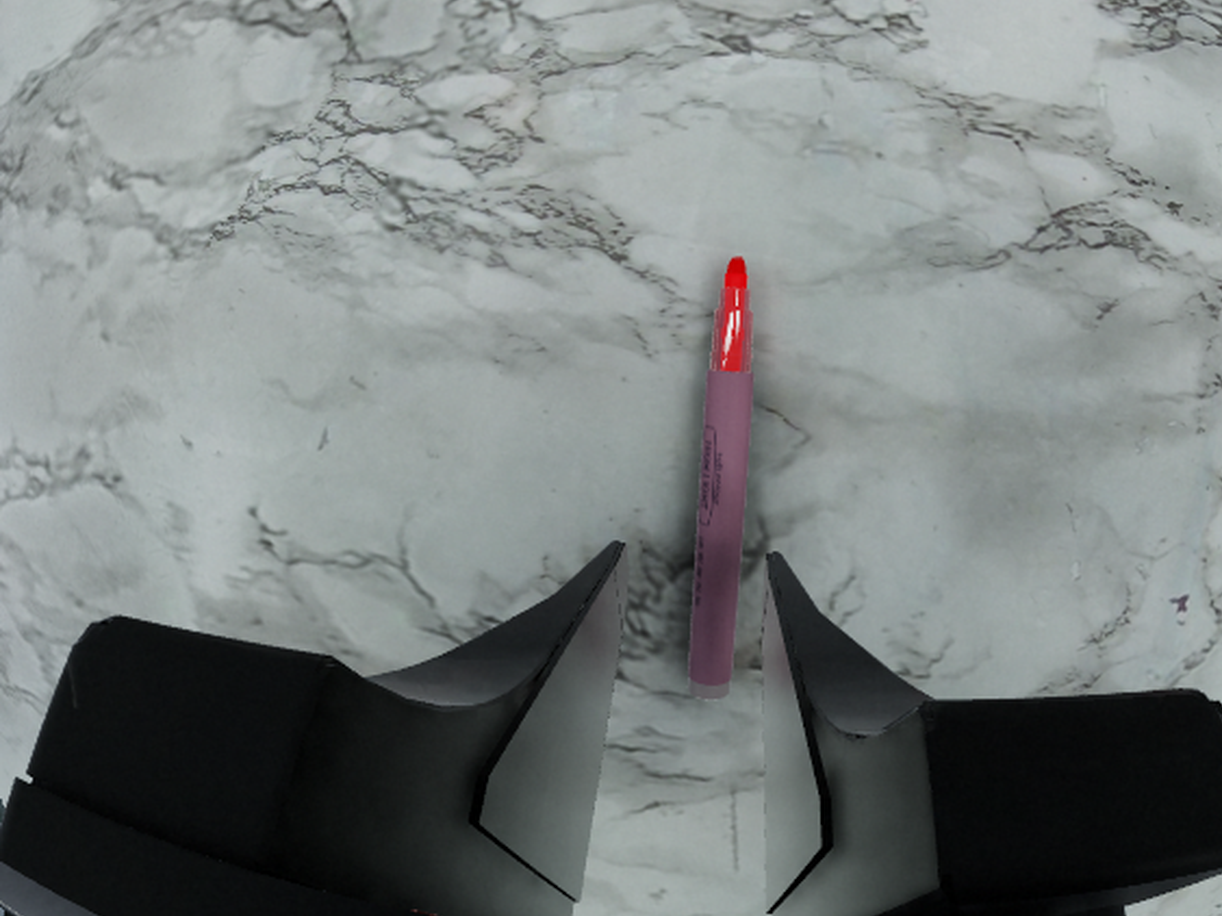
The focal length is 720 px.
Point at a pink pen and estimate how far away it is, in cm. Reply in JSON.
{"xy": [734, 320], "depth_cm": 15.4}
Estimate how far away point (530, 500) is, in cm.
17.5
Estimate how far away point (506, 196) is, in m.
0.166
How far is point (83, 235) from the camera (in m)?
0.178
